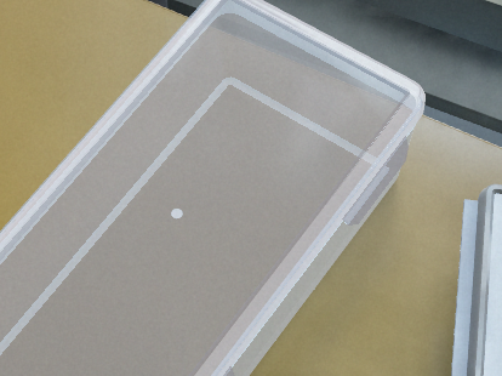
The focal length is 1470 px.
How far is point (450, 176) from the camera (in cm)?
57.9
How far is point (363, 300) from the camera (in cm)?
55.3
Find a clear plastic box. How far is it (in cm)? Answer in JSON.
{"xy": [263, 193], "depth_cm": 51.5}
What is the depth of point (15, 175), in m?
0.594
